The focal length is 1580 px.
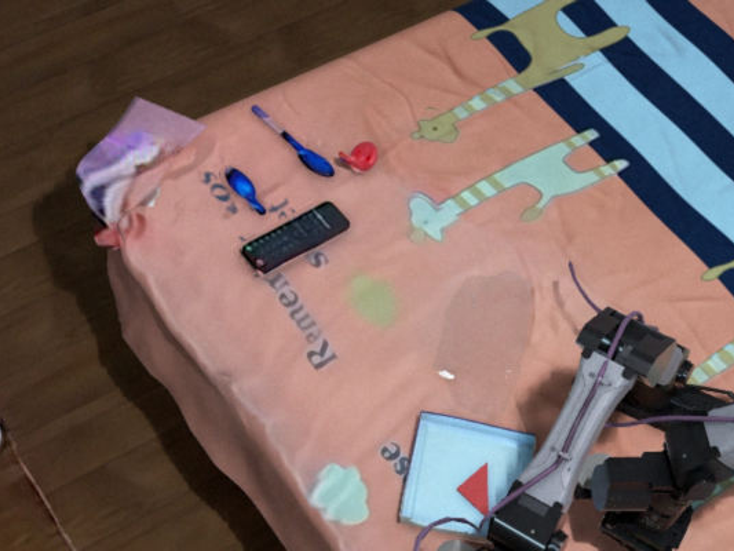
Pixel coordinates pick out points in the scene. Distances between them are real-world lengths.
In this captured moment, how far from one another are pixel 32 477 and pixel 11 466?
1.69 inches

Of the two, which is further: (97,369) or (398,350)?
(97,369)

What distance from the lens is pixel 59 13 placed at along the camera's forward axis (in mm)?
3363

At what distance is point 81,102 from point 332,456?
4.242ft

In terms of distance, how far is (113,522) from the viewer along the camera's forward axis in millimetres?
2615

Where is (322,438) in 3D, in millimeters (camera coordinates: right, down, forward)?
(-61, 227, 2202)

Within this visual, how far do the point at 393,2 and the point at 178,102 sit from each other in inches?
21.27

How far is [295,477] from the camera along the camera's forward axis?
220.0 cm

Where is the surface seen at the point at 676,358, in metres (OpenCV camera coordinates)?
(0.405, 0.109, 2.066)

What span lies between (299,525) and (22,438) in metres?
0.679

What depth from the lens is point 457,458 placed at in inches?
85.78

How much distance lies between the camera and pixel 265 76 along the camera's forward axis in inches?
128.52

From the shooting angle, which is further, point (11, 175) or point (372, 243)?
point (11, 175)

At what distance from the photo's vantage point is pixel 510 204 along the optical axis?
2459mm

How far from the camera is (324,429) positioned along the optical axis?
221.0 centimetres

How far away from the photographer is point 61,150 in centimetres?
312.0

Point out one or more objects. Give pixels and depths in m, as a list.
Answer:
- red triangle tile (478, 493): 2.145 m
- bedspread (378, 292): 2.351 m
- red toy (362, 163): 2.458 m
- black remote control (288, 243): 2.386 m

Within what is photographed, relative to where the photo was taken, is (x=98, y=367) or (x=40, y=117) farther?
(x=40, y=117)
